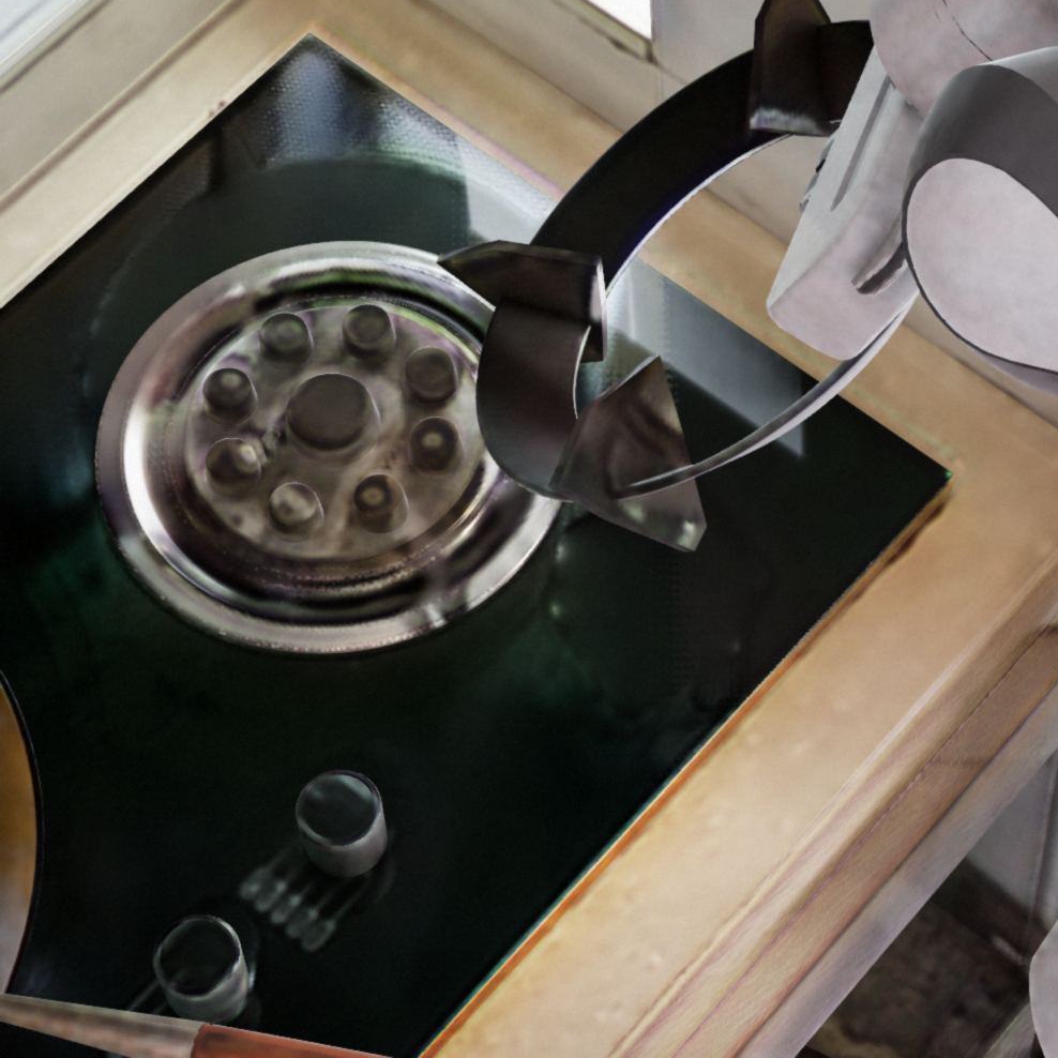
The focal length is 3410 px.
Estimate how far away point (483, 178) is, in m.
1.747
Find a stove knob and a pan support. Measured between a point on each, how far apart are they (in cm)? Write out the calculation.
Stove knob: at (215, 977), depth ~ 147.6 cm
Pan support: at (802, 88), depth ~ 138.0 cm
Gap across the image ~ 45.2 cm
Depth gap = 147.6 - 138.0 = 9.6 cm
Total distance = sqrt(gap across the image**2 + depth gap**2) = sqrt(45.2**2 + 9.6**2) = 46.2 cm
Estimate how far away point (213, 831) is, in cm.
155.2
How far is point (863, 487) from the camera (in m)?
1.643
